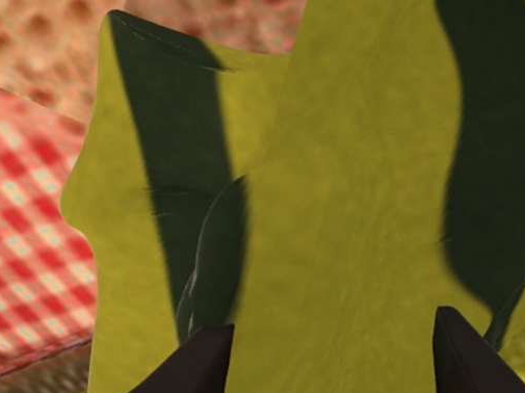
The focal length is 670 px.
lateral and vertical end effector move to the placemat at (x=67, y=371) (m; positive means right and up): [-0.081, -0.066]
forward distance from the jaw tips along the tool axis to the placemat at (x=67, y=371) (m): 0.053
